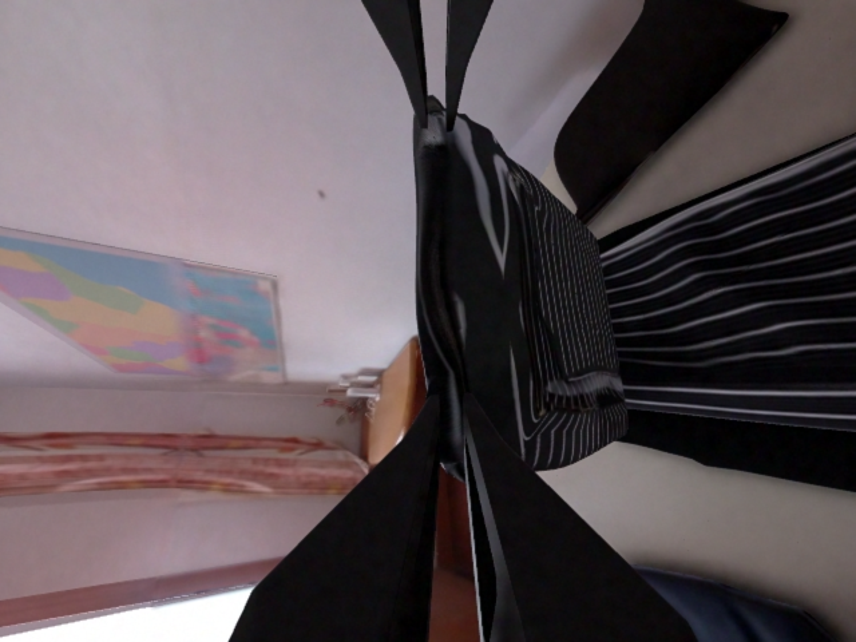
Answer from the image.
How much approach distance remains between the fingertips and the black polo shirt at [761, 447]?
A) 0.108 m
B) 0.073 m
B)
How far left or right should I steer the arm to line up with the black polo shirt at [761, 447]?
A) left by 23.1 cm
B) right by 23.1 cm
B)
